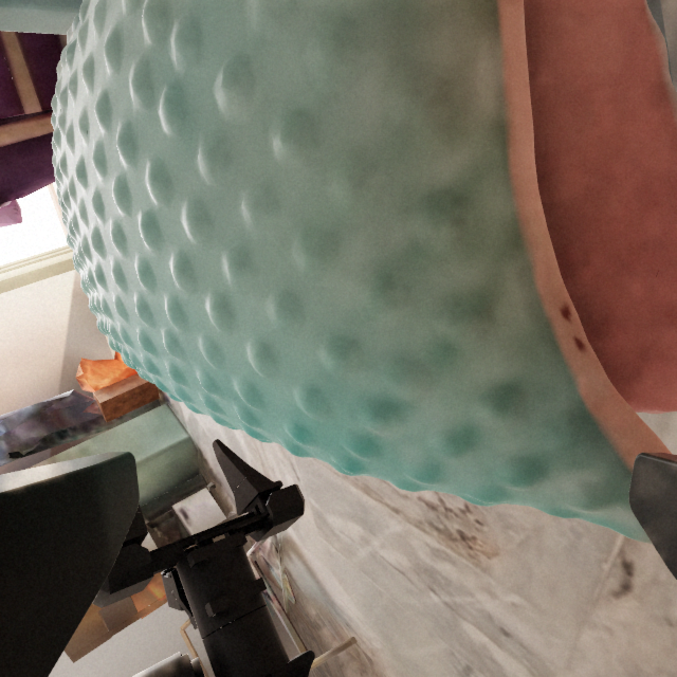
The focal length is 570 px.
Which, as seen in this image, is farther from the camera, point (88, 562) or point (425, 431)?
point (425, 431)

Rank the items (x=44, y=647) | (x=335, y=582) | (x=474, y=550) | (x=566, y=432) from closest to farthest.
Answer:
(x=44, y=647)
(x=566, y=432)
(x=474, y=550)
(x=335, y=582)

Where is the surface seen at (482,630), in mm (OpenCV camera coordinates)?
(284, 576, 1130)

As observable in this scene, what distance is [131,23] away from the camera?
6.85 inches

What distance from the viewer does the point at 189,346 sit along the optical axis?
0.692 ft

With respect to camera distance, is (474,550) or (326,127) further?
(474,550)

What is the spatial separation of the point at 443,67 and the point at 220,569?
0.43 m

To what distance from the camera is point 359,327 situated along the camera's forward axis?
153 mm

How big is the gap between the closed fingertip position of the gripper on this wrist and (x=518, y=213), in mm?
75

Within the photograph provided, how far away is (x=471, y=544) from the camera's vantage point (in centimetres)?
103.8

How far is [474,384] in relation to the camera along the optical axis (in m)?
0.15

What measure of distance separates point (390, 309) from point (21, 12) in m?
0.32

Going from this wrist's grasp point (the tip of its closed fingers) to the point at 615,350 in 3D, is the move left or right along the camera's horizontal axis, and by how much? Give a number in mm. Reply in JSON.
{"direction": "right", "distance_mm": 87}

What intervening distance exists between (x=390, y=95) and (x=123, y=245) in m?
0.13

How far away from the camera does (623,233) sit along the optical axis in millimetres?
182

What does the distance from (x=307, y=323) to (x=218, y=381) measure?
0.06 meters

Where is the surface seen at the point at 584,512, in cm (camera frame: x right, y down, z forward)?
(7.2, 5.1, 16.8)

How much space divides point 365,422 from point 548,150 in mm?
101

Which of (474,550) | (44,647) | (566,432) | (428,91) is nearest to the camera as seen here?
(44,647)

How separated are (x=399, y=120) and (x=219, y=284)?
77mm

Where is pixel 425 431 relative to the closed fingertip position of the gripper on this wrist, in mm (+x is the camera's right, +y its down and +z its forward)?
(17, 3, 61)

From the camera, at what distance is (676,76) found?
481 mm

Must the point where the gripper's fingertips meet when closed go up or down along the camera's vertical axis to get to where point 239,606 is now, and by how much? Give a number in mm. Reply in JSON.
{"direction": "down", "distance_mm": 189}

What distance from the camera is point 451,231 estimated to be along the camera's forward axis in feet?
0.45

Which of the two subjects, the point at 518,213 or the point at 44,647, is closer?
the point at 44,647

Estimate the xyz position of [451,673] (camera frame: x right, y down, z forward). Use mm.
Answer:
(262, 778, 1334)

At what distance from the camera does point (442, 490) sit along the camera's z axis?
183 mm
